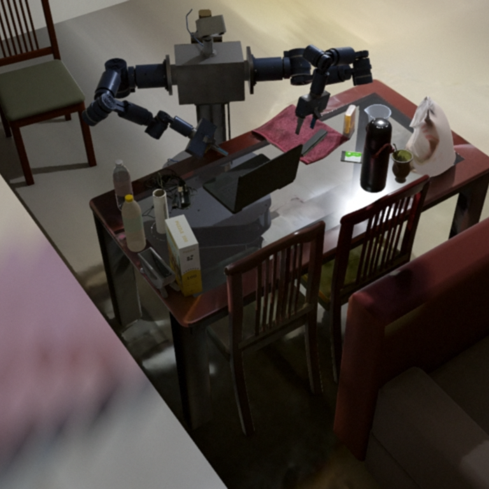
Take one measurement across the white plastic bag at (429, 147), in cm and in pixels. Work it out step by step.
Actual size ~ 31.1 cm
Endpoints: (417, 107), (438, 174)
Apparent size = sqrt((438 - 417)**2 + (174 - 107)**2) = 70 px
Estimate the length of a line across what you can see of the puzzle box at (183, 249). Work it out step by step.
Actual size ~ 31.1 cm
Endpoints: (179, 215), (189, 295)
Apparent size = sqrt((189 - 179)**2 + (295 - 215)**2) = 81 px
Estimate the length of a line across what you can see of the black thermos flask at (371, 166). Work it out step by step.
Actual size ~ 11.1 cm
Endpoints: (361, 165), (387, 169)
Apparent size = sqrt((387 - 361)**2 + (169 - 165)**2) = 26 px
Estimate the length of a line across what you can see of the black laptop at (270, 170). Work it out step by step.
Actual size ~ 40.3 cm
Endpoints: (216, 200), (300, 155)
Apparent size = sqrt((300 - 216)**2 + (200 - 155)**2) = 95 px
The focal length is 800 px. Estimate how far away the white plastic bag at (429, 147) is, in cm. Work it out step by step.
Depth = focal length * actual size / apparent size = 800 * 31.1 / 70 = 355.4 cm
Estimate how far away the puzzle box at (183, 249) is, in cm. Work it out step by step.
Depth = focal length * actual size / apparent size = 800 * 31.1 / 81 = 307.2 cm
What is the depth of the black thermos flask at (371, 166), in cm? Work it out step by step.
Depth = focal length * actual size / apparent size = 800 * 11.1 / 26 = 341.5 cm
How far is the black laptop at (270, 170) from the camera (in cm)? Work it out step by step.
Depth = focal length * actual size / apparent size = 800 * 40.3 / 95 = 339.4 cm
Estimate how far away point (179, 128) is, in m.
3.392
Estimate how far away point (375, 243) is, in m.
3.285
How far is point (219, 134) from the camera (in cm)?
403.7
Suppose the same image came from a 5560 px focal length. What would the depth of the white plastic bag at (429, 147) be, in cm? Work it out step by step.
Depth = focal length * actual size / apparent size = 5560 * 31.1 / 70 = 2470.2 cm
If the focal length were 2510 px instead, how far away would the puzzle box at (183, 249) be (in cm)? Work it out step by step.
Depth = focal length * actual size / apparent size = 2510 * 31.1 / 81 = 963.7 cm
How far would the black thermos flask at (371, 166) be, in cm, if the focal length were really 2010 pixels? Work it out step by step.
Depth = focal length * actual size / apparent size = 2010 * 11.1 / 26 = 858.1 cm
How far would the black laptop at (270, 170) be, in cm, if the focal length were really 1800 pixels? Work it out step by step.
Depth = focal length * actual size / apparent size = 1800 * 40.3 / 95 = 763.6 cm
